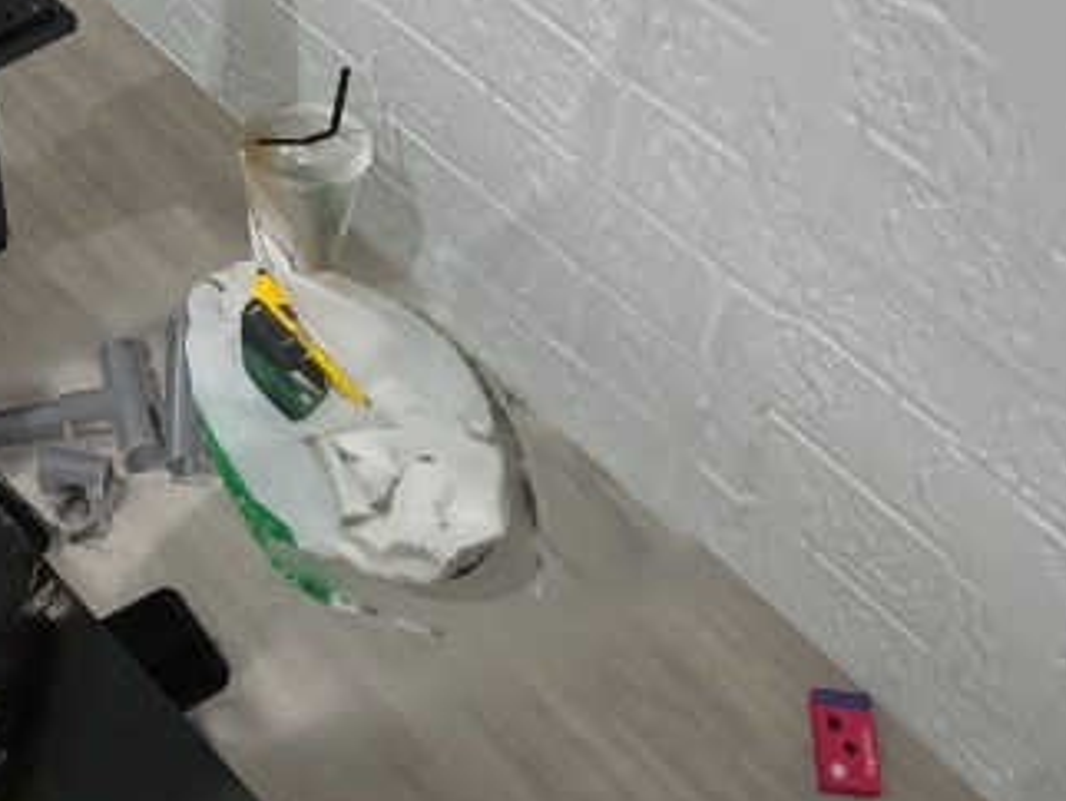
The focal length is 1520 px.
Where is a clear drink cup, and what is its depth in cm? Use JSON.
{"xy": [296, 236], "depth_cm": 111.2}
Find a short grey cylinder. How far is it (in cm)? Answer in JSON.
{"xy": [71, 471], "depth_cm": 102.5}
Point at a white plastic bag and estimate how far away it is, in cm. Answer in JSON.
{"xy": [435, 465], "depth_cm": 103.2}
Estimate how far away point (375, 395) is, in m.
1.076
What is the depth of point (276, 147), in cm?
108.7
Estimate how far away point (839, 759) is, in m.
0.961
